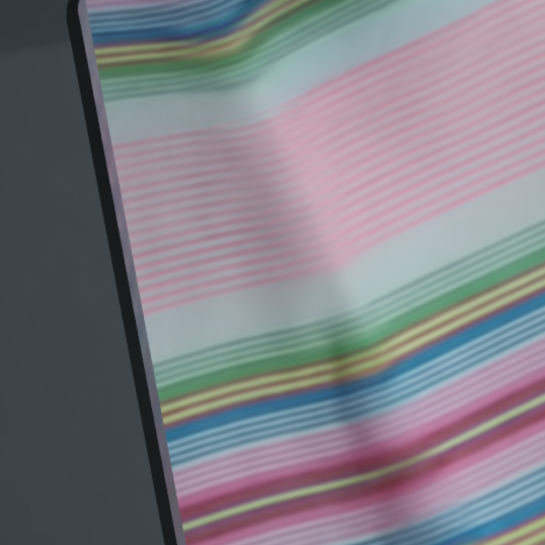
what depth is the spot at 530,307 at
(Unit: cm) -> about 105.5 centimeters
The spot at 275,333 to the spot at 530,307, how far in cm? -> about 6.2 centimeters
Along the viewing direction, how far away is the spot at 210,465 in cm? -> about 103.2 centimeters
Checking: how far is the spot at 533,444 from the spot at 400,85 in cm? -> about 11.5 centimeters
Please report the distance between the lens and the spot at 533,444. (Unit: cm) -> about 103.3 centimeters
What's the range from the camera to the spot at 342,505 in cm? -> about 102.9 centimeters
